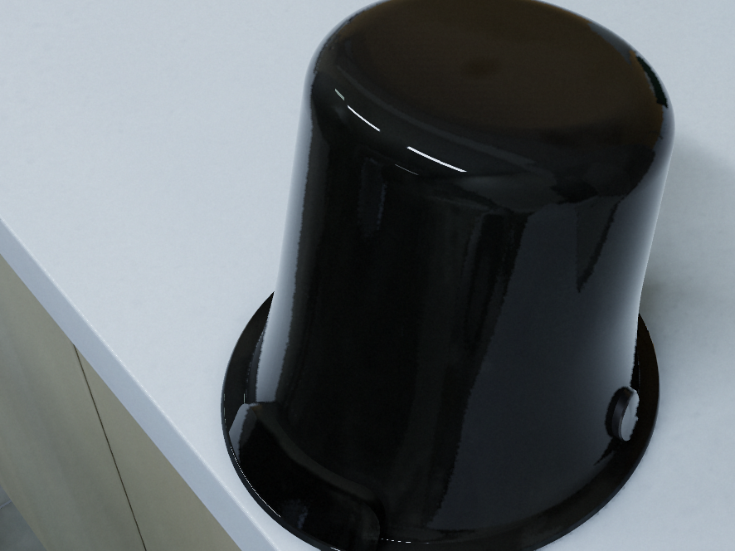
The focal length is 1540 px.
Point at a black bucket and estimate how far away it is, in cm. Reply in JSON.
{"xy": [459, 414], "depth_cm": 53.4}
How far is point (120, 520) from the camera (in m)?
0.94
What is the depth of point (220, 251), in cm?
67.2
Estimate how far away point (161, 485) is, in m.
0.77
